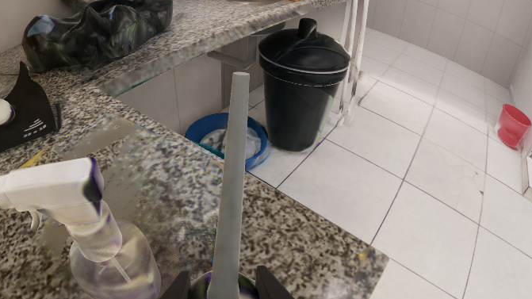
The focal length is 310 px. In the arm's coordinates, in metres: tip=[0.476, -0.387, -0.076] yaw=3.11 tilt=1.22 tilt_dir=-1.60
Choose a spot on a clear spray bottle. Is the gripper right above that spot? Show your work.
Clear spray bottle: pixel (117, 277)
Going straight down, the gripper lands at: (223, 290)
Offset right in the picture ≈ -0.069 m
Offset up in the picture ≈ 0.036 m
Picture right, in the arm's axes = (cos(yaw), sin(yaw)) = (cos(3.11), sin(3.11)) = (-1.000, 0.032)
Picture up, in the arm's axes = (-sin(yaw), cos(yaw)) = (-0.032, -1.000)
Move = offset right × picture right + offset up × picture up = -0.069 × (-1.000, 0.032) + 0.036 × (-0.032, -1.000) = (0.068, -0.038) m
Goal = tip + move = (0.476, -0.387) + (0.068, -0.038) = (0.544, -0.425) m
Distance to move = √(0.068² + (-0.038)²) = 0.078 m
Lined up (within 0.02 m)? 0.078 ≥ 0.02, so no
